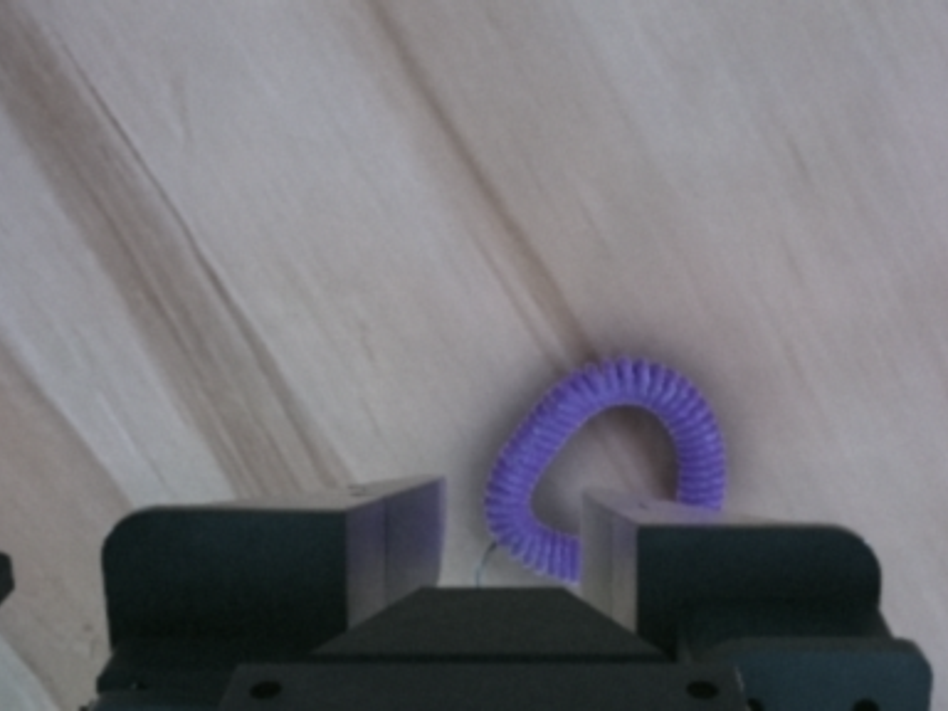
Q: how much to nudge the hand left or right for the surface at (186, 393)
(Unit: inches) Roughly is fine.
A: 3 in to the left
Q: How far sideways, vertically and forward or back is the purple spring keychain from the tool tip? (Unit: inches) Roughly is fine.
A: 0 in to the right; 0 in up; 1 in forward
